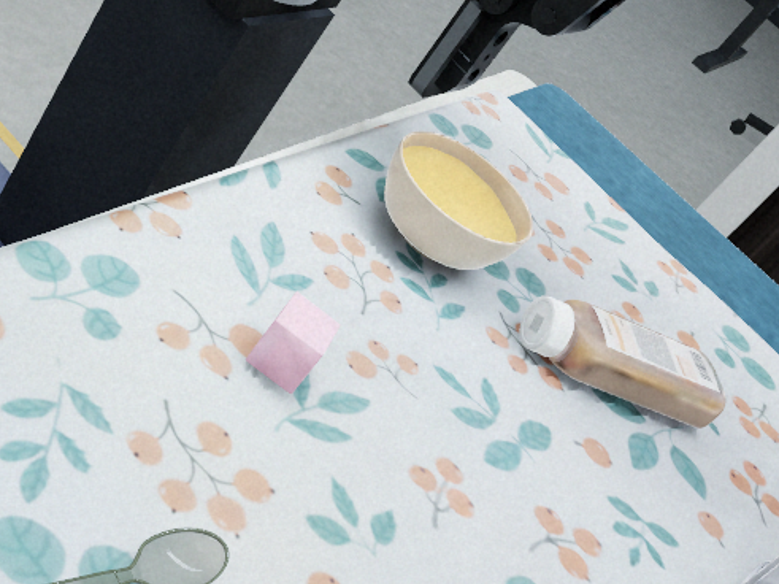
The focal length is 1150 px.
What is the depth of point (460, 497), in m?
0.671
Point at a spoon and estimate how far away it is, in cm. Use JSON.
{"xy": [173, 551], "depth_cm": 52.9}
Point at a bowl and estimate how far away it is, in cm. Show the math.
Position in the image: (441, 181)
Edge pixels: (396, 149), (505, 258)
Apparent size = √((505 - 396)² + (258 - 149)²) = 154 px
Real size ≈ 11.0 cm
Depth = focal length × real size / apparent size = 1150 × 11.0 / 154 = 82.1 cm
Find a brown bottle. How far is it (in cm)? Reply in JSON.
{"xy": [690, 392], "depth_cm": 84.5}
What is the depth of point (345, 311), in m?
0.745
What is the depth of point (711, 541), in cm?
77.9
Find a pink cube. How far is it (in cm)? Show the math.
Position in the image: (299, 327)
Edge pixels: (268, 377), (319, 309)
Apparent size = √((319 - 268)² + (377 - 309)²) = 85 px
Real size ≈ 4.9 cm
Depth = focal length × real size / apparent size = 1150 × 4.9 / 85 = 66.3 cm
